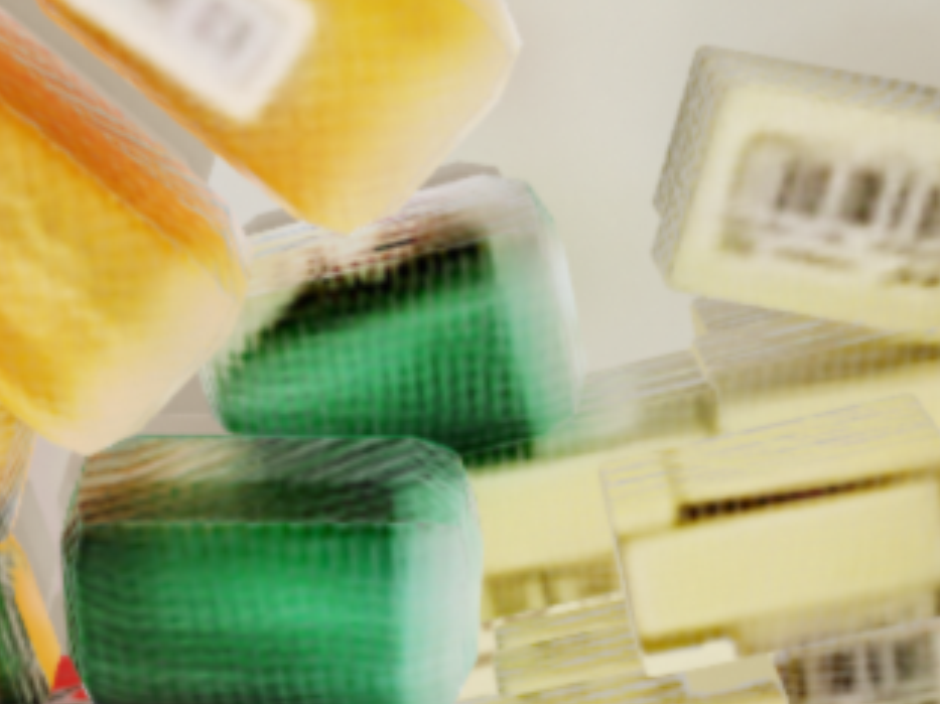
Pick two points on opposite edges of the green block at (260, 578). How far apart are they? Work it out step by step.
Real size ~ 3.6 cm
Edges: (64, 578), (480, 578)
Apparent size = 480 - 64 = 416 px
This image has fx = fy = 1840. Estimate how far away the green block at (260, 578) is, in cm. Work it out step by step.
Depth = focal length * real size / apparent size = 1840 * 3.6 / 416 = 15.9 cm
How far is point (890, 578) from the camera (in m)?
0.181
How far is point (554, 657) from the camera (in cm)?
20.1
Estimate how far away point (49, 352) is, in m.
0.150
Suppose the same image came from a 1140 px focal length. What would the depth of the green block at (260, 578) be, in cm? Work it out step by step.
Depth = focal length * real size / apparent size = 1140 * 3.6 / 416 = 9.9 cm
